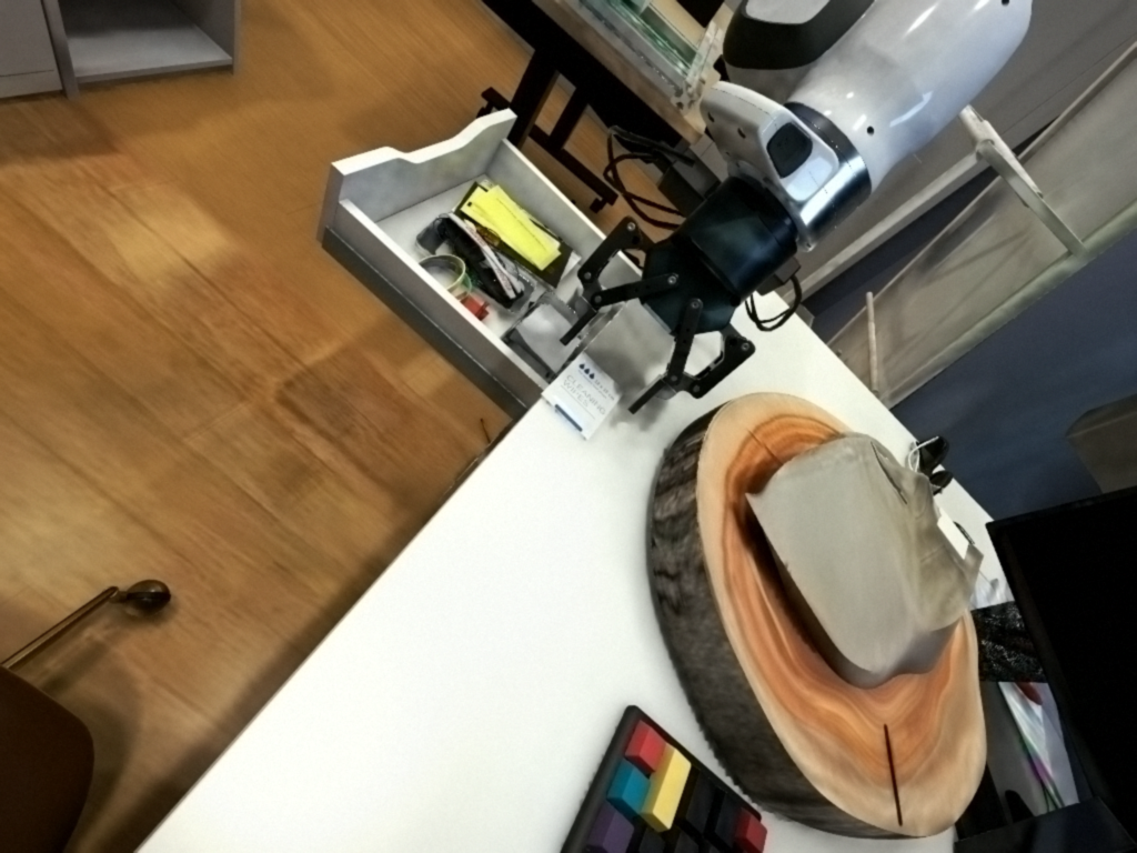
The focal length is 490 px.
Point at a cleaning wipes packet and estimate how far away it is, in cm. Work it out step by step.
Position in the image: (596, 393)
Edges: (562, 372), (606, 415)
Span in pixels = sqrt((606 - 562)^2 + (415 - 372)^2) = 62 px
Actual span: about 5.3 cm
Distance from the camera = focal length * actual span / span in pixels = 490 * 5.3 / 62 = 41.9 cm
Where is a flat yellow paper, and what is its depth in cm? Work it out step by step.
Position in the image: (542, 258)
Edges: (484, 193), (551, 260)
Span in pixels = sqrt((551 - 484)^2 + (260 - 193)^2) = 95 px
Actual span: about 12.8 cm
Distance from the camera = focal length * actual span / span in pixels = 490 * 12.8 / 95 = 66.0 cm
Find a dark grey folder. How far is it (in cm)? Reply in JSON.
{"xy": [554, 269], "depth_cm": 70.5}
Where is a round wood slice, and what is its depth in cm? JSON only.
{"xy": [725, 620], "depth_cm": 32.0}
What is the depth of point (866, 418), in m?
0.72
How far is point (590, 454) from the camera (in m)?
0.40
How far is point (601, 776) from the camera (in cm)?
28.4
